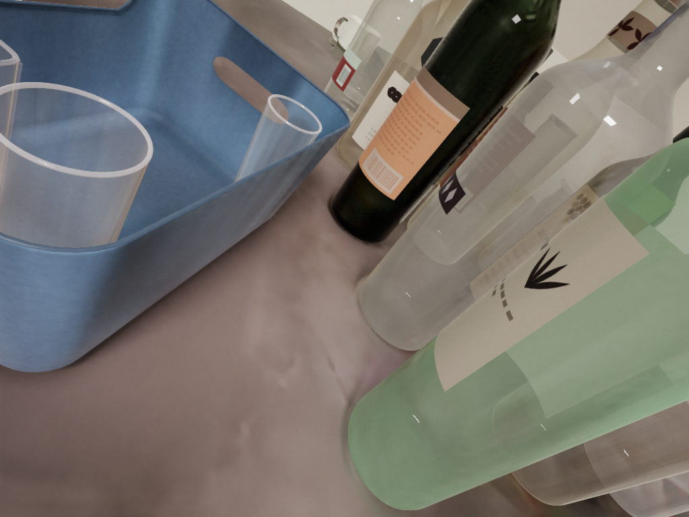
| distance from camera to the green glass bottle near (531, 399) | 5.9 inches. |
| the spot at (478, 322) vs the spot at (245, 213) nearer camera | The spot at (478, 322). |
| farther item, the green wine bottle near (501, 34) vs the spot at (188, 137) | The spot at (188, 137). |
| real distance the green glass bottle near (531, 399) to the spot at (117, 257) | 5.9 inches. |
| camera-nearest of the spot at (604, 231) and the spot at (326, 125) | The spot at (604, 231). |
